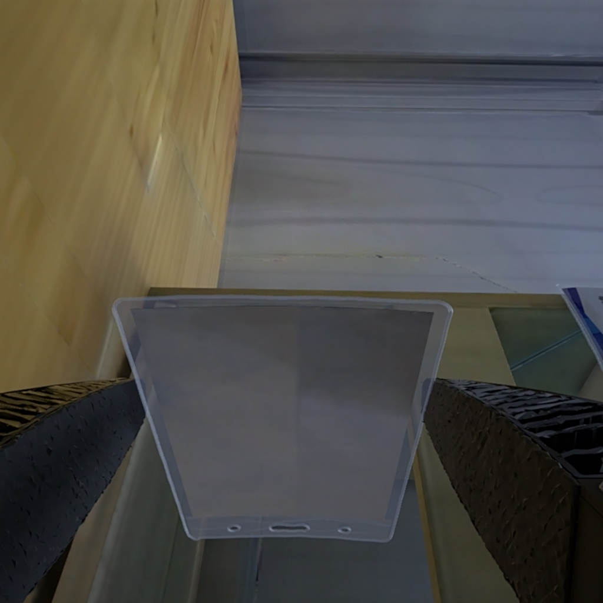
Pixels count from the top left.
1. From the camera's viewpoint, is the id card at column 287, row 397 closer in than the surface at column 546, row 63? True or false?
True.
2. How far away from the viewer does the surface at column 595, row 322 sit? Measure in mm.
259
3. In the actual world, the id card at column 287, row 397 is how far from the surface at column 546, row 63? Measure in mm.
743
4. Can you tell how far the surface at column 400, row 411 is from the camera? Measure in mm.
133
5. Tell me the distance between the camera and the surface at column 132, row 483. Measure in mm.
218
